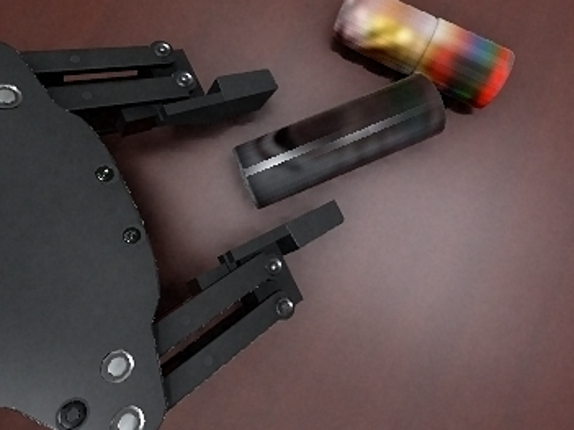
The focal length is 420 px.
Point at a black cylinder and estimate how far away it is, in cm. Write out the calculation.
Pixel: (391, 121)
Edge pixels: (368, 128), (441, 98)
Size in the image = √((441 - 368)² + (128 - 98)²) = 79 px
True size ≈ 2.6 cm
Depth = focal length · true size / size in the image = 420 · 2.6 / 79 = 13.8 cm
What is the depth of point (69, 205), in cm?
8.7
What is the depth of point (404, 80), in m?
0.141
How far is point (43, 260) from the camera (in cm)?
8.2
